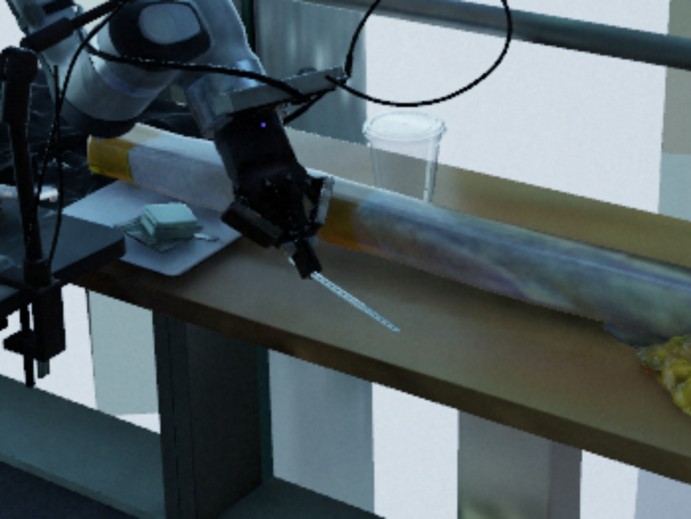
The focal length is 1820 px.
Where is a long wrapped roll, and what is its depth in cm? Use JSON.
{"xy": [418, 232], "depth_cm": 188.9}
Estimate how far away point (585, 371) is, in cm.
172.6
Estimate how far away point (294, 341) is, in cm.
182.9
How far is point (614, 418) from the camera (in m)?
1.642
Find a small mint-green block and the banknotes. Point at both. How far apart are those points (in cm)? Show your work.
Small mint-green block: at (183, 218), depth ≈ 199.4 cm
Banknotes: at (145, 238), depth ≈ 197.9 cm
Difference across the image ≈ 4.6 cm
Depth difference = 199.4 - 197.9 = 1.5 cm
Straight-line distance = √(difference across the image² + depth difference²) = √(4.6² + 1.5²) = 4.8 cm
